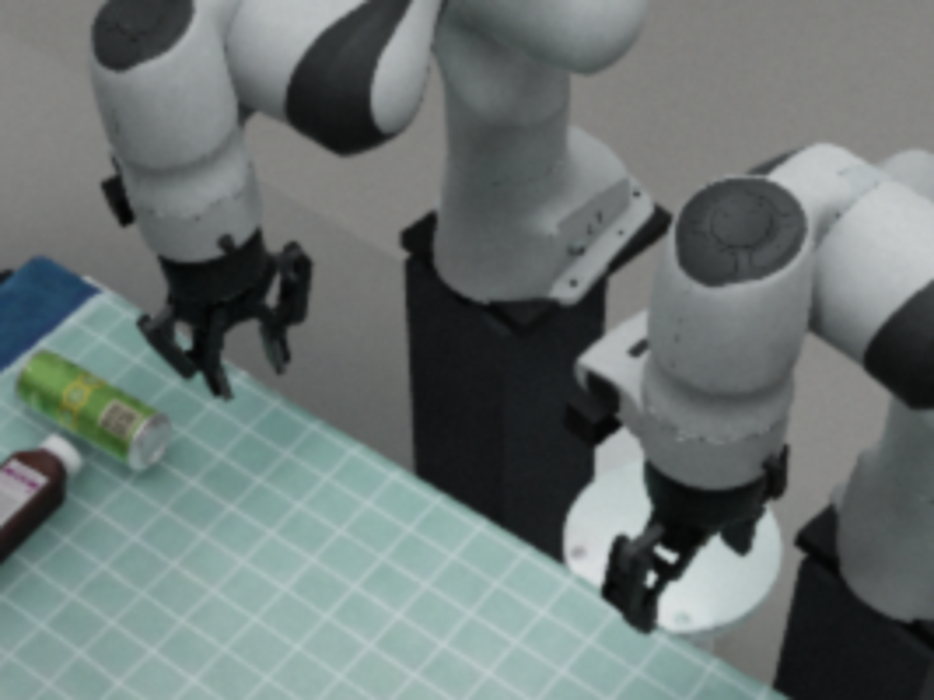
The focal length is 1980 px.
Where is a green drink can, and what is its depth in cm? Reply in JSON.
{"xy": [57, 400], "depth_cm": 178.4}
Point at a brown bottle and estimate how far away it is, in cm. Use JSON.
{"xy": [22, 481], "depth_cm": 174.2}
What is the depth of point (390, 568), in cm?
171.4
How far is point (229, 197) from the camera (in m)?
1.317
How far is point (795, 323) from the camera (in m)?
1.070
